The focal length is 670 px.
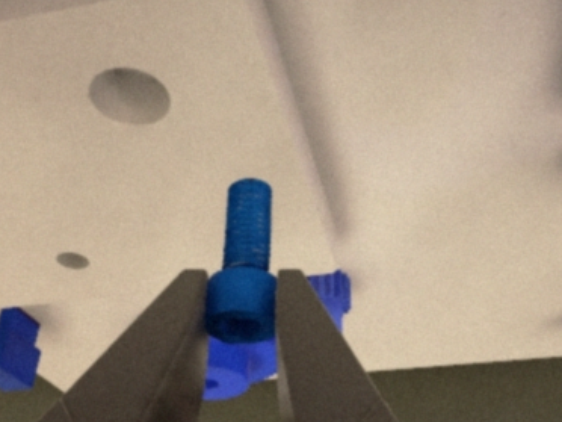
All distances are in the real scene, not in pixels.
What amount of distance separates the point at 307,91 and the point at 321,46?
0.046 ft

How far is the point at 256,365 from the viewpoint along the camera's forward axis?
0.269m

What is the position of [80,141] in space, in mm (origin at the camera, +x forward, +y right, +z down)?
(155, -46, -16)

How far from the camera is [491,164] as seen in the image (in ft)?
0.587

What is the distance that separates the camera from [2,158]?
160mm

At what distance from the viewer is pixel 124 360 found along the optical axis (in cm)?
8.6

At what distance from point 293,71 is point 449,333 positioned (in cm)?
15.2

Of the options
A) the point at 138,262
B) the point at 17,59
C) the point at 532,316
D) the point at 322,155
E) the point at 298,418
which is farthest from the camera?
the point at 532,316

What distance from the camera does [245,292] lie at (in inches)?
4.14

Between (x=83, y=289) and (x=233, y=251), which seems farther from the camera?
(x=83, y=289)

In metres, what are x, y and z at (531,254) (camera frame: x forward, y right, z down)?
(0.216, 0.081, 0.014)

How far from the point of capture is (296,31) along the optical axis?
0.472 feet

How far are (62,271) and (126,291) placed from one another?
0.068ft

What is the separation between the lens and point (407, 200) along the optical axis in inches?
7.60

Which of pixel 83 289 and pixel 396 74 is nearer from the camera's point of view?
pixel 396 74

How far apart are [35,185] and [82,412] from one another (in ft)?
0.341

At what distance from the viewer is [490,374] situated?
0.319 meters
